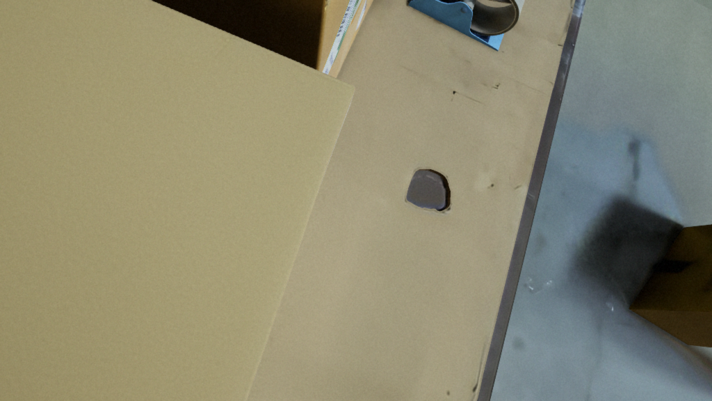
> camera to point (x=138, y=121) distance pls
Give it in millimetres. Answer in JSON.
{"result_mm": 224}
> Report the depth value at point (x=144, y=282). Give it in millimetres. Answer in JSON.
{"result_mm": 212}
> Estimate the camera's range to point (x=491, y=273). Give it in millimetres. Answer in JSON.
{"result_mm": 523}
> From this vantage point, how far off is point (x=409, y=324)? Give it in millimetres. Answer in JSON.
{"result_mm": 489}
